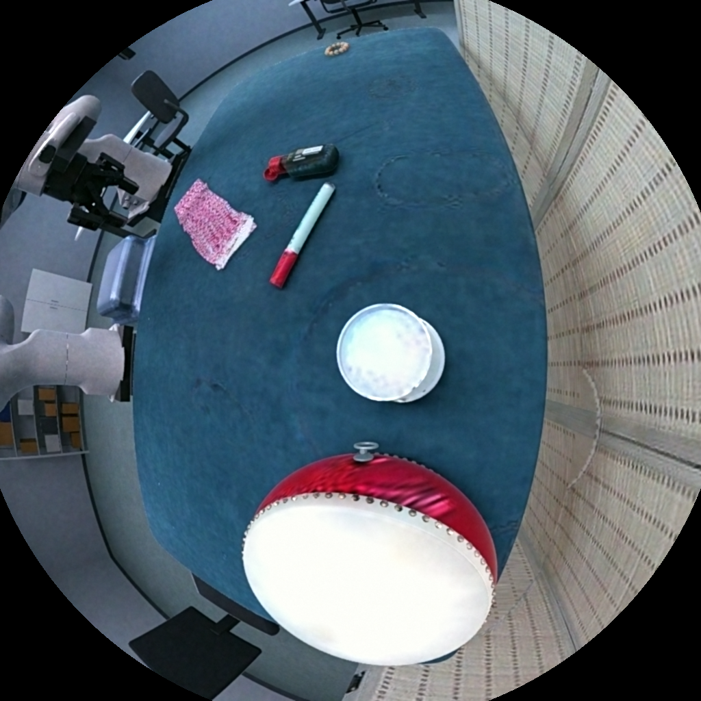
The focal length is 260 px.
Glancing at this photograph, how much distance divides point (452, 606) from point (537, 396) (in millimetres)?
193

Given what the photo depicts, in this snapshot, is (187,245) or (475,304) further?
(187,245)

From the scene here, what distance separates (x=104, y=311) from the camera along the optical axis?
0.513 m

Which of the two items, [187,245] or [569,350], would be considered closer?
[187,245]

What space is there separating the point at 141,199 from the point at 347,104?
57.3 centimetres

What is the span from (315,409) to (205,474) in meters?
0.232

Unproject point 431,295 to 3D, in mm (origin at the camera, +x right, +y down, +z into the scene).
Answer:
(79, -54, 241)

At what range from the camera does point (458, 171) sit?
23.9 centimetres

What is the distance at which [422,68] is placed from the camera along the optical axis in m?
0.267

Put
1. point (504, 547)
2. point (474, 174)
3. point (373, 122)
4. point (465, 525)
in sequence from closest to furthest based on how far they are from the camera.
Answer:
1. point (465, 525)
2. point (504, 547)
3. point (474, 174)
4. point (373, 122)

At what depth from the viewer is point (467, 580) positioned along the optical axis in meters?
0.107

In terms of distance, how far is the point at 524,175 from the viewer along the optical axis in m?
0.460

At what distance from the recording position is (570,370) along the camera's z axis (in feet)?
1.424

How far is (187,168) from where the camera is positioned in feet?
1.486

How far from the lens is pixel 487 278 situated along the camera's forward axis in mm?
223

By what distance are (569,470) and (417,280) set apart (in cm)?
60.2

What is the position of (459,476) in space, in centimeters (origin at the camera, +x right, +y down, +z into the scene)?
(10.6, 12.2, 21.5)
